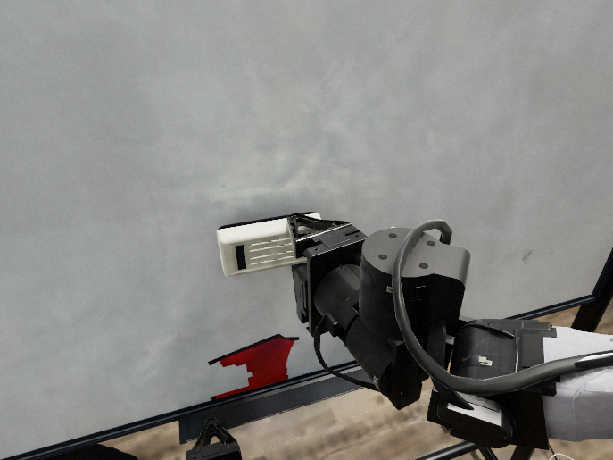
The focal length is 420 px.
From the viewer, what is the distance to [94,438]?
0.593 meters

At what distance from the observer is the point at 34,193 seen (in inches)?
15.59

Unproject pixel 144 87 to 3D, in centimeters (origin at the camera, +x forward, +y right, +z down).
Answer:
(37.6, -14.5, -12.7)

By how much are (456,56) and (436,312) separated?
0.308m

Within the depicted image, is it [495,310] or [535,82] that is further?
[495,310]

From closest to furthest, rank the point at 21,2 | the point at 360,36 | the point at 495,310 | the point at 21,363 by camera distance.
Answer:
the point at 21,2 < the point at 360,36 < the point at 21,363 < the point at 495,310

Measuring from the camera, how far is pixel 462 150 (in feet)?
1.715

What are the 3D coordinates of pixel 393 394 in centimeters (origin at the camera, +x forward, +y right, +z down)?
(32.2, 6.7, 12.6)

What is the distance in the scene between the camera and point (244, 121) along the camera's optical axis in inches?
16.54

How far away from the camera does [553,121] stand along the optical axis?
1.781ft

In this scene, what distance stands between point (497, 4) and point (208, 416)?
643mm

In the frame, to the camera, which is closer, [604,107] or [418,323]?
[418,323]

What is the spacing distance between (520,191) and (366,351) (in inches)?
15.84

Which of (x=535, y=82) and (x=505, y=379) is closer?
(x=505, y=379)

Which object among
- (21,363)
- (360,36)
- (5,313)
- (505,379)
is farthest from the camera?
(21,363)

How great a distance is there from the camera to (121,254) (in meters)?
0.457

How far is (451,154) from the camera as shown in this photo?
1.708 feet

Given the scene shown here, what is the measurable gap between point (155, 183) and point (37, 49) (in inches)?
5.76

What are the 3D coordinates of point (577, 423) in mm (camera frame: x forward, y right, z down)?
(264, 171, 122)

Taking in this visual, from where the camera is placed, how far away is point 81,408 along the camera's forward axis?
558 millimetres

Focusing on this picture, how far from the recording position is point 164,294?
50.2 centimetres

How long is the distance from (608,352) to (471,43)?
0.336 meters

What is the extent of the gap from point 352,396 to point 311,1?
146.0 centimetres
